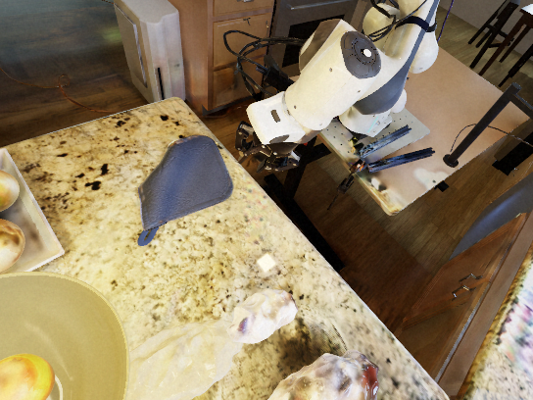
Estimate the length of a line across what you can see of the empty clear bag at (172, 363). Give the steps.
True size: about 10.4 cm
Opposite edges: (158, 333), (190, 399)
Size in the image = sqrt((190 - 158)^2 + (399 - 333)^2) = 73 px
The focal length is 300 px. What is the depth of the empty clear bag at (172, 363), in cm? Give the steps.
Distance from the camera = focal length * true size / size in the image = 300 * 10.4 / 73 = 42.7 cm
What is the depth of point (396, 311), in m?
1.515
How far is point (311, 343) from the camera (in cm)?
51.5
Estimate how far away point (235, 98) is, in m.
2.004
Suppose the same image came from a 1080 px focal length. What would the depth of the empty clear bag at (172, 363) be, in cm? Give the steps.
Distance from the camera = focal length * true size / size in the image = 1080 * 10.4 / 73 = 153.9 cm
